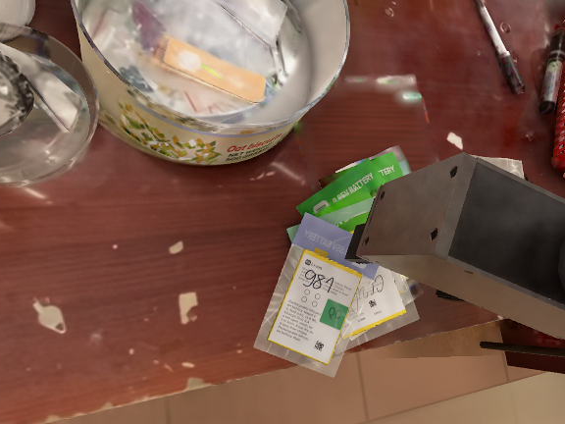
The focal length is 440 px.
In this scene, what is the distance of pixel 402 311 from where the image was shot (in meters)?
0.392

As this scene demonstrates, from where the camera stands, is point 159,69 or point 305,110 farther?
point 159,69

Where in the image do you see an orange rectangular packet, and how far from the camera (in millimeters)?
(239, 75), 379 millimeters

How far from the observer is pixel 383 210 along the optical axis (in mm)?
230

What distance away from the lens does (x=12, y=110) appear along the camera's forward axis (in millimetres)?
325

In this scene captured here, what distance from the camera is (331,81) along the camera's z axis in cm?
33.8

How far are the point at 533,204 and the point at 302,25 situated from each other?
318 millimetres

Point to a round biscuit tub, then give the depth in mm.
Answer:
(116, 96), 320 mm

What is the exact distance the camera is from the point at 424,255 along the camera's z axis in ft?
0.564

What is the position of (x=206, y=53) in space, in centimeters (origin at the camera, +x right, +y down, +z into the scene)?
(-6.3, -13.2, 37.0)

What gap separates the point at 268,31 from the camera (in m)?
0.400

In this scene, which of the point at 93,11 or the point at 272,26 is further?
the point at 272,26

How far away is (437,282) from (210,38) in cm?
27.7

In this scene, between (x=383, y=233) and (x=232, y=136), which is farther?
(x=232, y=136)

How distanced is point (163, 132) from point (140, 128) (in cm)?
2.4

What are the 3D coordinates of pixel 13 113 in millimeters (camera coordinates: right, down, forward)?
(-194, -71, 327)

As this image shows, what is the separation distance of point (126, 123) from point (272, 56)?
5.74 inches

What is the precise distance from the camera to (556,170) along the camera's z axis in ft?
1.712

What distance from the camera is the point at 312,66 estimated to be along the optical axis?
0.422 m

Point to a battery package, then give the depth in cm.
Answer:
[336,295], 37.9 cm
